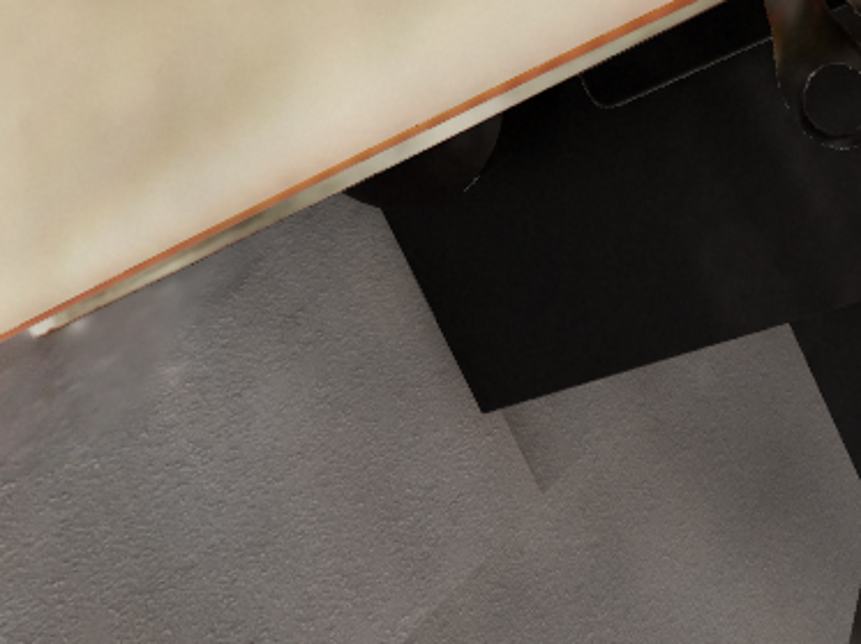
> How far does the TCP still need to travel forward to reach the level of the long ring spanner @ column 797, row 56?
That'd be 36 cm.
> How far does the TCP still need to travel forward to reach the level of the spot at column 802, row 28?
That'd be 36 cm.
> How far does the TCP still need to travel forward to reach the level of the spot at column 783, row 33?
That'd be 37 cm.
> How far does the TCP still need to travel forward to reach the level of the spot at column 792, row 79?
That'd be 36 cm.
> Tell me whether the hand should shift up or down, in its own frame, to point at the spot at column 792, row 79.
In the gripper's own frame, the vertical direction toward the spot at column 792, row 79 is down.
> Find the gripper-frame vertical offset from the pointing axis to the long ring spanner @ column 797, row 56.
You'd move 5 cm down.
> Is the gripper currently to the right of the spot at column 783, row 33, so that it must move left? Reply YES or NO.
NO.
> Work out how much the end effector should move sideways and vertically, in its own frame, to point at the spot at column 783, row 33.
The in-plane displacement from the gripper axis to the spot at column 783, row 33 amounts to 14 cm right and 4 cm down.
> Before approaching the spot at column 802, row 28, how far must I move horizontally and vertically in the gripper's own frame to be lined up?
It's 14 cm right and 4 cm down in the gripper's frame.
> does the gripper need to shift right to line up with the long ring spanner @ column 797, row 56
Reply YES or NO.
YES.
